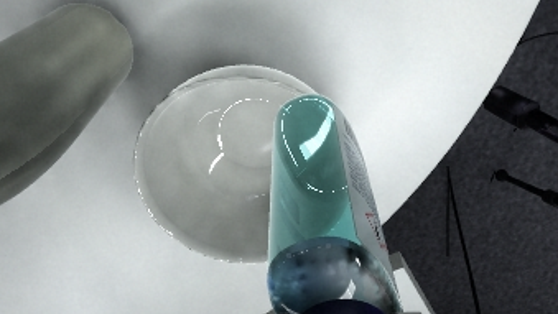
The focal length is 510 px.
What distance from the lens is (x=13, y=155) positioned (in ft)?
0.760

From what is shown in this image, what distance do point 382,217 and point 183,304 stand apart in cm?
22.4

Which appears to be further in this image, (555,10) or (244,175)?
(555,10)

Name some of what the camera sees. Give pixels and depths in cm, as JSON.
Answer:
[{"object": "metal bottle", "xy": [76, 71], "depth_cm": 29.1}, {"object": "teal hand sanitizer bottle", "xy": [316, 153], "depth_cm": 14.4}]

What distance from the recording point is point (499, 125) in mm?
1212

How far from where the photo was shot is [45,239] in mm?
490

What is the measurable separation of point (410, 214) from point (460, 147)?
0.743ft

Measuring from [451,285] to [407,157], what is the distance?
3.804 feet

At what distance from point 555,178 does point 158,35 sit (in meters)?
1.198

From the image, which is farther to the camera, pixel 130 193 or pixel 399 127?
pixel 130 193

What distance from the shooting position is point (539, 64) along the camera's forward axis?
3.724 ft

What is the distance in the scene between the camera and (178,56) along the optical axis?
396mm

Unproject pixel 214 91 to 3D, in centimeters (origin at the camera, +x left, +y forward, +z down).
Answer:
(4.9, 38.8, -5.1)

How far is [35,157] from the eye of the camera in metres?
0.246

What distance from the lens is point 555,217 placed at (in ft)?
4.377

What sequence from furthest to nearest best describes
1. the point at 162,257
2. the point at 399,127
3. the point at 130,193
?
the point at 162,257
the point at 130,193
the point at 399,127

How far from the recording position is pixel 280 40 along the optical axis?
1.267ft

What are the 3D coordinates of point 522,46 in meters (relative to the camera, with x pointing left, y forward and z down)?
(-0.542, 1.117, -0.246)
